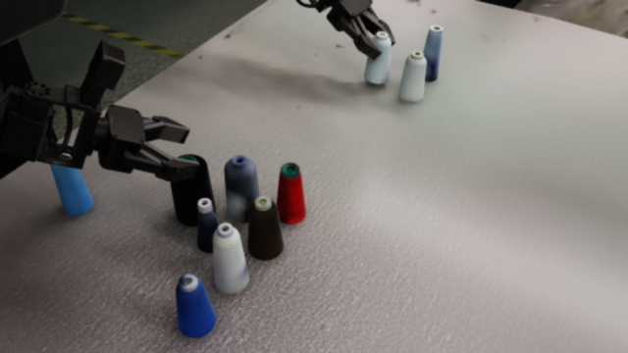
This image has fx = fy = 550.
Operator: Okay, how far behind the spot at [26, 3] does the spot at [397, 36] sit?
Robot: about 527 mm
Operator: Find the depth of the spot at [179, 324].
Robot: about 730 mm
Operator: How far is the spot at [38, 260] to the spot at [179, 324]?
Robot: about 260 mm
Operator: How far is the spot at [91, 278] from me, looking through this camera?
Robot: about 800 mm
